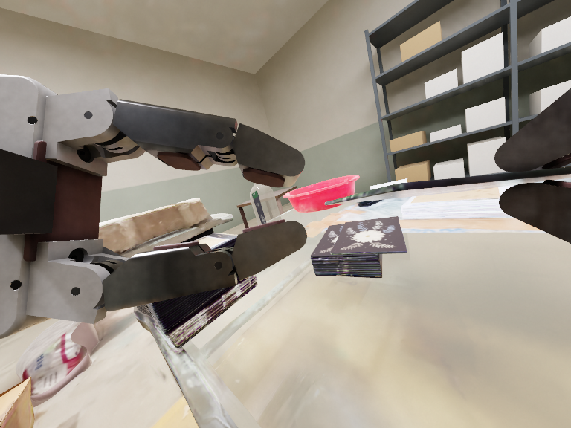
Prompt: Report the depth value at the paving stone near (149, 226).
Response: I'd say 14.1 in.

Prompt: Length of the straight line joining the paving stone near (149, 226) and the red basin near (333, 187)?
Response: That's roughly 26.4 in.

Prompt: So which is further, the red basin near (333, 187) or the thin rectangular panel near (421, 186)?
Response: It's the red basin.

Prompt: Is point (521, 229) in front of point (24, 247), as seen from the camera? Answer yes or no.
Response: No.

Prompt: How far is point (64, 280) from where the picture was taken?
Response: Approximately 4.1 in.

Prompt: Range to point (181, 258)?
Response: That's 4.5 in.

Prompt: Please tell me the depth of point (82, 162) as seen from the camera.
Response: Maybe 5.0 in.

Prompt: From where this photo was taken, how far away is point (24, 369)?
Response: I'd say 31.0 in.

